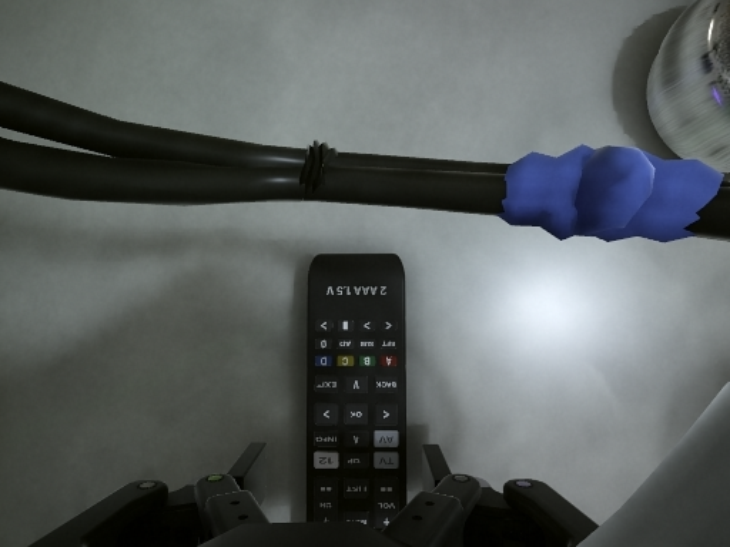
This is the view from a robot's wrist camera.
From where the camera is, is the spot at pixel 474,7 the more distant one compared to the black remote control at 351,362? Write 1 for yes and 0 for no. 1
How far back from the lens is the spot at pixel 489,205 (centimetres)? 6.9 centimetres
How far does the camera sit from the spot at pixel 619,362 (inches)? 8.3 inches
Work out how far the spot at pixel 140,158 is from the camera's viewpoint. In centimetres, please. 6.3 centimetres
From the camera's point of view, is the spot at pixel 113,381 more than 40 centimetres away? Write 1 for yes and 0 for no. 0
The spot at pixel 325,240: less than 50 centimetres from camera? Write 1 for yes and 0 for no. 1
